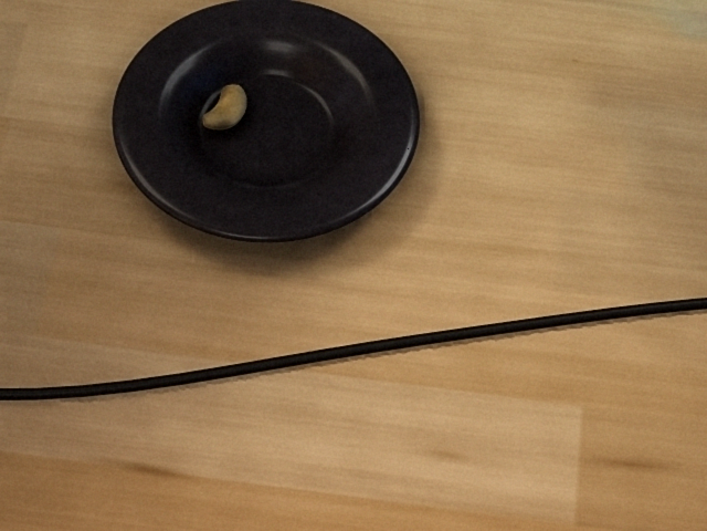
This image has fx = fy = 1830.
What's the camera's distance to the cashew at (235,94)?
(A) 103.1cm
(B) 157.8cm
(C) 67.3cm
C
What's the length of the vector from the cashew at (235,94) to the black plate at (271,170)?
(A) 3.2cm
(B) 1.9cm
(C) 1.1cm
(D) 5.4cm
A
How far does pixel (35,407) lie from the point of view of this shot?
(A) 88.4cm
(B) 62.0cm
B
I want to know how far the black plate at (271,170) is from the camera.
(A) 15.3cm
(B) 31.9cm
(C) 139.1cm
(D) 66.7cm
D
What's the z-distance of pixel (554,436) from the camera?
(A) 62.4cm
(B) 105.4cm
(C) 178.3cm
A
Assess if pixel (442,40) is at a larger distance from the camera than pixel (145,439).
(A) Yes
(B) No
A
